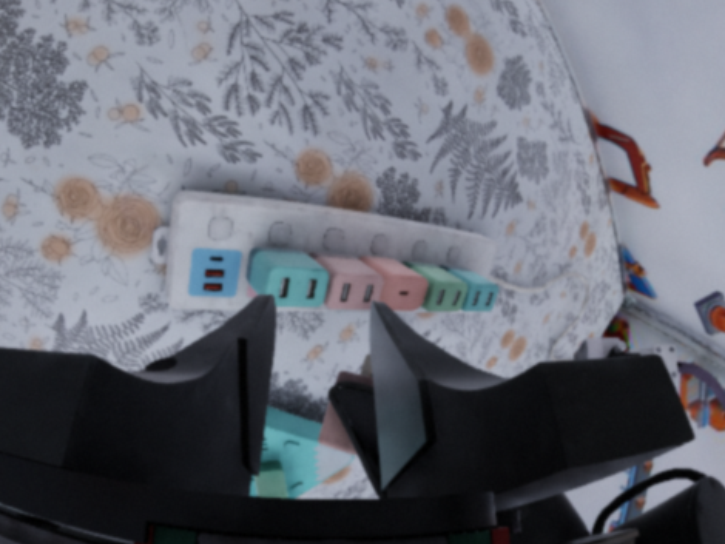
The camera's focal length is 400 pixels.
Out of the pink plug @ (350, 295) and the spot at pixel (441, 43), the one further from the camera is the spot at pixel (441, 43).
The camera depth at the white power strip @ (199, 273) is 24.7 cm.
The green plug @ (441, 285) lies at roughly 29.6 cm from the camera.
